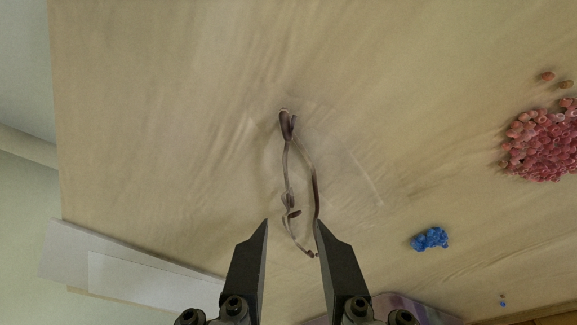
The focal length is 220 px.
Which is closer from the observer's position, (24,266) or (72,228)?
(72,228)

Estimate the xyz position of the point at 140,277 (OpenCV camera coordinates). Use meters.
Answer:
(-0.175, 0.135, 0.264)

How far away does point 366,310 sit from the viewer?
69mm

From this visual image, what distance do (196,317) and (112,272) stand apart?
27.3cm

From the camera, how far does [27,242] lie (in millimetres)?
844

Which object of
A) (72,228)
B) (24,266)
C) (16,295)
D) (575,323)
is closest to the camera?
(72,228)

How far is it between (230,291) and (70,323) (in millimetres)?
1134

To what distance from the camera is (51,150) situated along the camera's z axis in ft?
3.540

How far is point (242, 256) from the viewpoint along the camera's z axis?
96 millimetres

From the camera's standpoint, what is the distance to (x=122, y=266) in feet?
0.813

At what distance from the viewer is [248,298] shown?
7.9cm

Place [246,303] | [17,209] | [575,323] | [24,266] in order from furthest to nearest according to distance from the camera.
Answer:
[17,209], [24,266], [575,323], [246,303]

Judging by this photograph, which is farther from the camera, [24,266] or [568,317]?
[24,266]

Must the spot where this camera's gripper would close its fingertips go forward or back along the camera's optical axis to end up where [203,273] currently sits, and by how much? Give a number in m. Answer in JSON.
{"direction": "forward", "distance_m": 0.115}

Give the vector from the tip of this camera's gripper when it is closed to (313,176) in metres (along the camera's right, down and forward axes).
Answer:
(0.014, -0.028, 0.011)

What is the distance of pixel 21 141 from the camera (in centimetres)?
103.5

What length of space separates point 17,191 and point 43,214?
0.142 m

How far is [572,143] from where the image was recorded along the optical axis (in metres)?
0.121

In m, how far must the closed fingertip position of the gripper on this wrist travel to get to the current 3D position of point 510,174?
0.140

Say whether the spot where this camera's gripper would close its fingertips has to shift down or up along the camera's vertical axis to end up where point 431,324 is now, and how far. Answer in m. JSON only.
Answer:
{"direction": "down", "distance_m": 0.163}

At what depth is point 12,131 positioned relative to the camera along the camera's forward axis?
1043mm

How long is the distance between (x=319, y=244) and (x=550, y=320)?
387 mm

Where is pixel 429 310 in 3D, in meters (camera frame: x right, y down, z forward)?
(0.186, 0.194, 0.295)

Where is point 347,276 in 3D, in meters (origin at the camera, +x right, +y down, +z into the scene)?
(0.023, 0.044, 0.086)

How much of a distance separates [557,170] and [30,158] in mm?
1592

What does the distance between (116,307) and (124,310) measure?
1.20 inches

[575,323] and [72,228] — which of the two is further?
[575,323]
